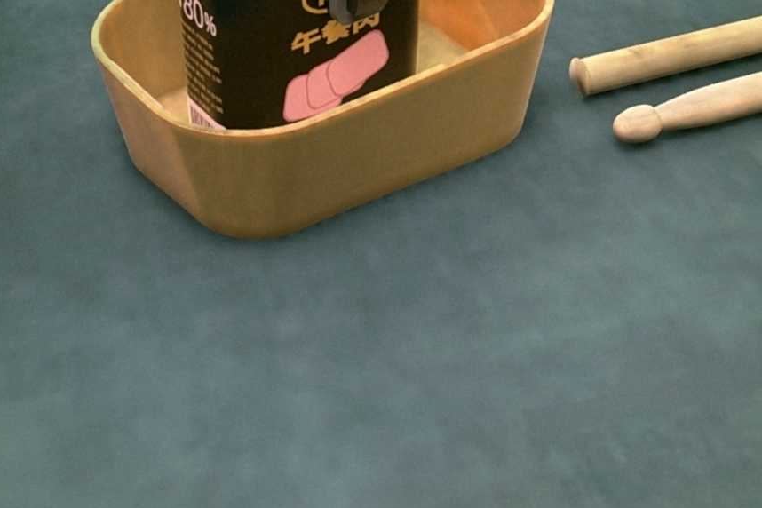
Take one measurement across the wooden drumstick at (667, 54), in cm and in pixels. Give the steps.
Actual size ~ 1.5 cm
Edges: (664, 39), (672, 74)
Size in the image = sqrt((672 - 664)**2 + (74 - 39)**2) = 36 px
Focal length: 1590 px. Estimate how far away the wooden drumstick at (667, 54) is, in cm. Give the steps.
Distance = focal length * actual size / size in the image = 1590 * 1.5 / 36 = 66.2 cm
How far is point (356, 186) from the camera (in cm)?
59.5
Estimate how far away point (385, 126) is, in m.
0.577
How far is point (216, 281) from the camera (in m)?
0.576
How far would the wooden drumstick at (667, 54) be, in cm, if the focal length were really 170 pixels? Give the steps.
Distance = focal length * actual size / size in the image = 170 * 1.5 / 36 = 7.1 cm
